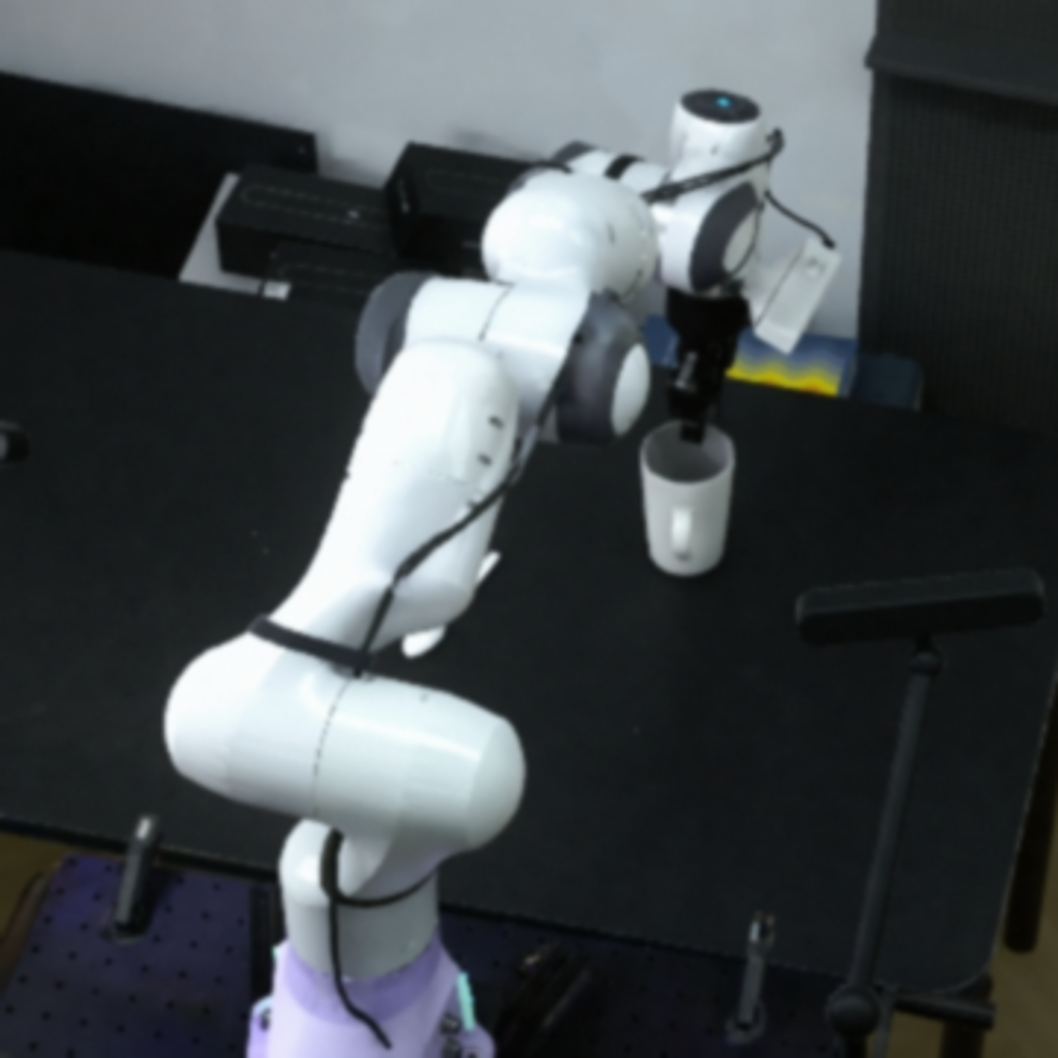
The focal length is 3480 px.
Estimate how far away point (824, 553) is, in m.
3.258
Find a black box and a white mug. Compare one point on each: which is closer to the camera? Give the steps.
Black box: at (362, 216), depth: about 375.3 cm
White mug: at (686, 530), depth: about 312.9 cm
Compare the depths: 312.9 < 375.3
Closer to the camera: white mug
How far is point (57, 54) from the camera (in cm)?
388.3
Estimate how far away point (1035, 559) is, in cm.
327.0
